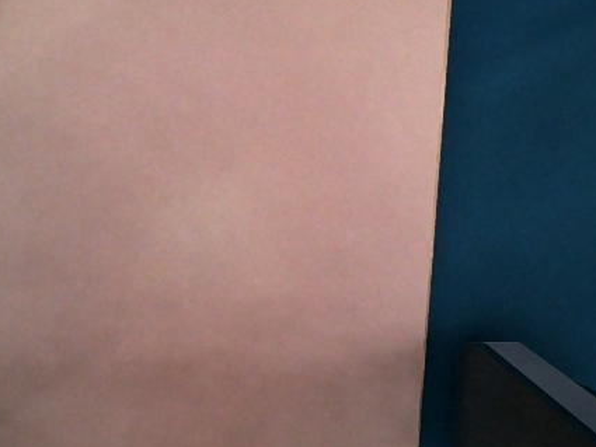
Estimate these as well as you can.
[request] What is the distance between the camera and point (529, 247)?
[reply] It's 4 inches away.
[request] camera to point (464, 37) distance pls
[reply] I'd say 3 inches.
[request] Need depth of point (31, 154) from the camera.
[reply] The camera is 3 inches from point (31, 154).
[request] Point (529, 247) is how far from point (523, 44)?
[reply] Roughly 1 inch.
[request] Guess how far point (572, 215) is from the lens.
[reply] Somewhere near 4 inches.
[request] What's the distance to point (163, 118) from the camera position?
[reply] Close to 3 inches.
